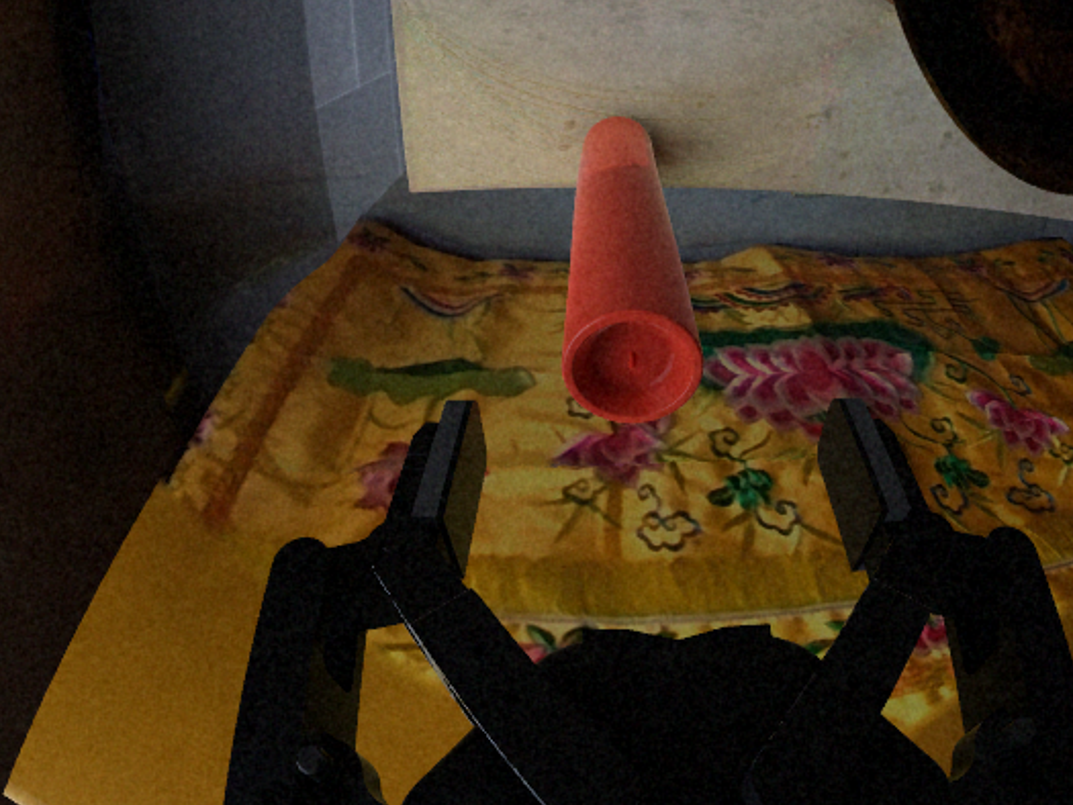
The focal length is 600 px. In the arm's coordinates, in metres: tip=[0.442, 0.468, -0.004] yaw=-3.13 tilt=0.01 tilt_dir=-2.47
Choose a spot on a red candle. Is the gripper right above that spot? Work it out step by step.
Red candle: at (610, 354)
Spot straight below the gripper: (650, 359)
Offset right in the image ≈ -0.011 m
Offset up in the image ≈ 0.002 m
Image right, in the arm's axes = (cos(yaw), sin(yaw)) = (cos(-3.13), sin(-3.13)) = (-1.000, -0.012)
Image up, in the arm's axes = (-sin(yaw), cos(yaw)) = (0.012, -1.000)
Move = offset right · image right + offset up · image up = -0.011 · (-1.000, -0.012) + 0.002 · (0.012, -1.000) = (0.011, -0.002) m
New position = tip + move = (0.442, 0.468) + (0.011, -0.002) = (0.453, 0.466) m
Length of the move = √(0.011² + (-0.002)²) = 0.011 m
Lined up (within 0.02 m)? 0.011 < 0.02, so yes
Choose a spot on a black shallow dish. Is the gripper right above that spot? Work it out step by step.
Black shallow dish: at (1024, 1)
Spot straight below the gripper: (650, 359)
Offset right in the image ≈ 0.141 m
Offset up in the image ≈ 0.110 m
Image right, in the arm's axes = (cos(yaw), sin(yaw)) = (cos(-3.13), sin(-3.13)) = (-1.000, -0.012)
Image up, in the arm's axes = (-sin(yaw), cos(yaw)) = (0.012, -1.000)
Move = offset right · image right + offset up · image up = 0.141 · (-1.000, -0.012) + 0.110 · (0.012, -1.000) = (-0.140, -0.112) m
New position = tip + move = (0.442, 0.468) + (-0.140, -0.112) = (0.302, 0.356) m
Length of the move = √((-0.140)² + (-0.112)²) = 0.179 m
Lined up (within 0.02 m)? 0.179 ≥ 0.02, so no
